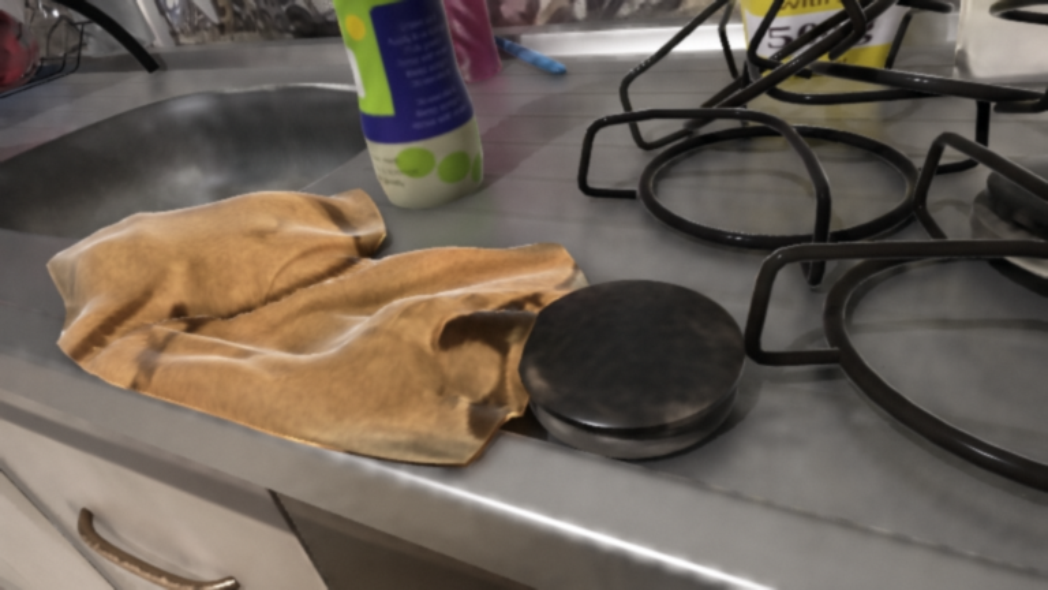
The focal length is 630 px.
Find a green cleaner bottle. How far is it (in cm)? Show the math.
Pixel: (388, 51)
Opposite edges: (360, 109), (465, 85)
Span in pixels = √((465 − 360)² + (109 − 85)²) = 108 px
Real span ≈ 6.1 cm
Distance = focal length × real span / span in pixels = 630 × 6.1 / 108 = 35.6 cm
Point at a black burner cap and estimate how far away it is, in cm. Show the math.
Pixel: (584, 361)
Opposite edges: (525, 343), (736, 393)
Span in pixels = √((736 − 525)² + (393 − 343)²) = 217 px
Real span ≈ 7.2 cm
Distance = focal length × real span / span in pixels = 630 × 7.2 / 217 = 20.9 cm
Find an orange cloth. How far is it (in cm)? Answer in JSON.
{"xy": [188, 301], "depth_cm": 28.4}
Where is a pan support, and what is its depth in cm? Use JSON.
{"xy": [899, 163], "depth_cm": 31.7}
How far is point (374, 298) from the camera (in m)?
0.291
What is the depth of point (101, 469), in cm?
36.4
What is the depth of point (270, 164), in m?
0.735
